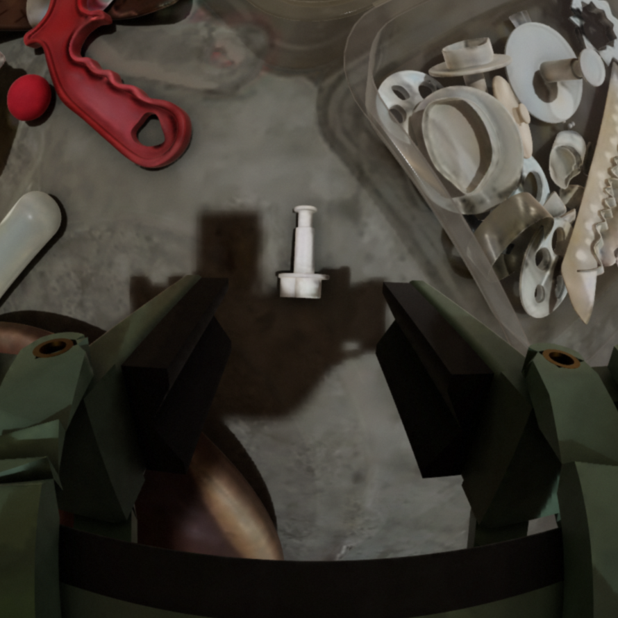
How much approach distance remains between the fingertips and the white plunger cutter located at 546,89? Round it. approx. 7 cm
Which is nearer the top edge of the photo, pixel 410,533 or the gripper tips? the gripper tips
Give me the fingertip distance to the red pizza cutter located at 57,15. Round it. approx. 20 cm
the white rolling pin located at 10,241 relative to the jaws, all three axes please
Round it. left 14 cm, up 2 cm, forward 5 cm
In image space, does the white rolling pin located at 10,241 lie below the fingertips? no
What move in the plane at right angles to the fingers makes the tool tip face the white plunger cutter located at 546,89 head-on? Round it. right 12 cm, up 10 cm
